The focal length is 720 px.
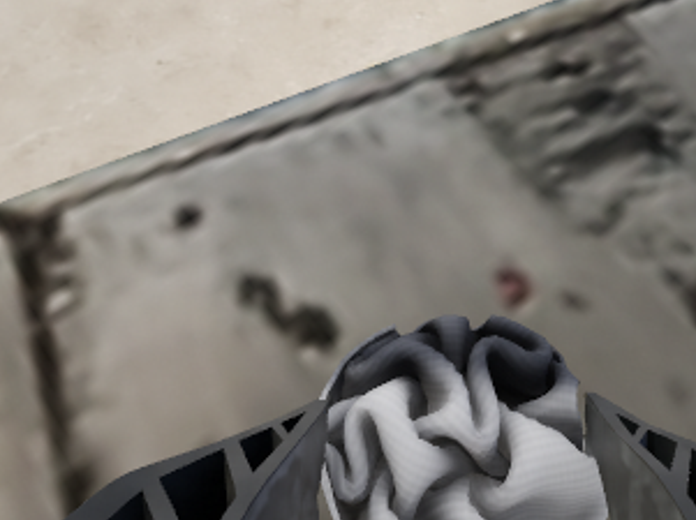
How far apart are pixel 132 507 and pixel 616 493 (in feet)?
0.20

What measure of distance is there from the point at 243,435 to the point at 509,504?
40 mm

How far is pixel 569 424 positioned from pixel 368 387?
34 mm

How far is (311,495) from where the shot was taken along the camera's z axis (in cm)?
10.5

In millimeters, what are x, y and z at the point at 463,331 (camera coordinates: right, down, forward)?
(20, 12, 122)

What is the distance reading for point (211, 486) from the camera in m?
0.10

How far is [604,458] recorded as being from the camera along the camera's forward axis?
10.1cm

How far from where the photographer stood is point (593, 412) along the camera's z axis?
109mm

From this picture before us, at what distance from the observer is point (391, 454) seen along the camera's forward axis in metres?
0.11

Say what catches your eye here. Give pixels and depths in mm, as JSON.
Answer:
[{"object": "crumpled grey rag", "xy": [435, 495], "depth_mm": 112}]

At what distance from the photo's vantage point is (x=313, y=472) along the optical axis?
0.347 feet

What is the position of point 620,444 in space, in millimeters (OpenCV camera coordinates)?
(37, 25, 93)

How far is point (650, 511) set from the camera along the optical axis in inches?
3.16

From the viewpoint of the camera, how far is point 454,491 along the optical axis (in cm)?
11.0
